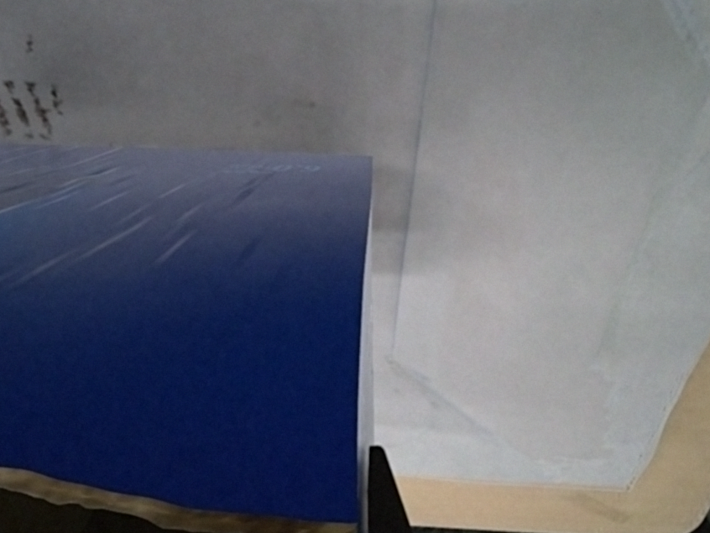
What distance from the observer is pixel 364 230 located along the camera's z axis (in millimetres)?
110

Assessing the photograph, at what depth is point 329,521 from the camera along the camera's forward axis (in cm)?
4.9

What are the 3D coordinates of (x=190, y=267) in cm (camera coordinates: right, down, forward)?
(-3.4, 0.0, 9.0)

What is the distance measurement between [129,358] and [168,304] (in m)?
0.014

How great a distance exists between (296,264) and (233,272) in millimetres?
13

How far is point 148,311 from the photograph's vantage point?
76 millimetres

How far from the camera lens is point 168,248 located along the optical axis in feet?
0.321

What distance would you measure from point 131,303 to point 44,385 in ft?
0.066

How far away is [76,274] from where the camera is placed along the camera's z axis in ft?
0.282

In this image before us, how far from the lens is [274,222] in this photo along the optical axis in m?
0.113

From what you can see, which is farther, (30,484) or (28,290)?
(28,290)

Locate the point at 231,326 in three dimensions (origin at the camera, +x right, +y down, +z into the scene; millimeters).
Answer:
(-21, 10, 73)

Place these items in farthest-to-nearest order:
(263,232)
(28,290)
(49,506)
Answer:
(49,506) > (263,232) > (28,290)

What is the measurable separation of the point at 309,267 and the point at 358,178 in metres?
0.072

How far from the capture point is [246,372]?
0.214 ft

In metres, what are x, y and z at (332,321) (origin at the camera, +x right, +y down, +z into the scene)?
(-0.004, 0.010, 0.077)

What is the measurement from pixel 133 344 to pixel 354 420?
36 mm

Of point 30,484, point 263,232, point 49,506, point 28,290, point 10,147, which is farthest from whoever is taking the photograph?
point 10,147

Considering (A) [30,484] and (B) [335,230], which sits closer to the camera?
(A) [30,484]

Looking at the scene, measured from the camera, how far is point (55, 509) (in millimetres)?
132

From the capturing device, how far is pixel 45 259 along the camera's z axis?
0.092 m

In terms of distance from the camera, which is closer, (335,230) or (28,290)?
(28,290)
